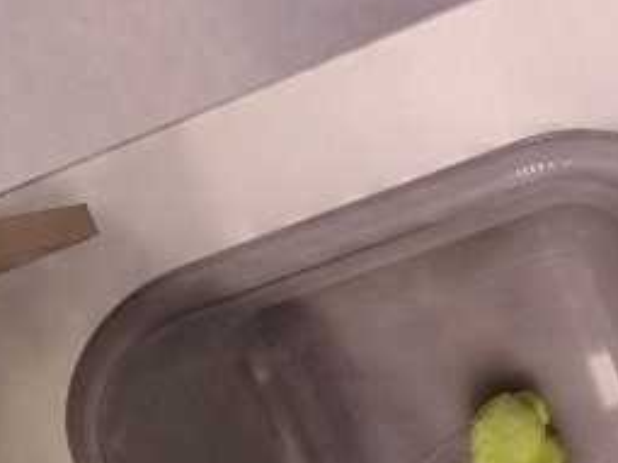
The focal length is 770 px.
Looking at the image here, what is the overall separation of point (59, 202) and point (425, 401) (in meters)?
0.13

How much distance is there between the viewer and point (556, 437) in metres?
0.24

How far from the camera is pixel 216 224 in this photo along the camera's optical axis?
0.21 m

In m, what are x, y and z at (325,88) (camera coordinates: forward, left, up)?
(0.193, -0.005, 0.035)

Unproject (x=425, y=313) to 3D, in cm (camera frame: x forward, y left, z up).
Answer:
(25.4, -3.9, -2.7)

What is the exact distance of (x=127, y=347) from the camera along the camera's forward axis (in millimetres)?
210

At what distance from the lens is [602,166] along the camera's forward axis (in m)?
0.17

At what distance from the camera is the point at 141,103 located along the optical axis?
3.128 ft

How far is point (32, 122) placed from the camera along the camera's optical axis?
1.00 m

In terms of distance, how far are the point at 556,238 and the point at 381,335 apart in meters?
0.07

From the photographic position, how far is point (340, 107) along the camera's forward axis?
192mm

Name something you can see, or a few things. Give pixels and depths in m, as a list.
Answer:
- green broccoli [495,449]: 0.228 m

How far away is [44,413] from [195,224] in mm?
68

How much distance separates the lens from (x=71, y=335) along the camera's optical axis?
222mm
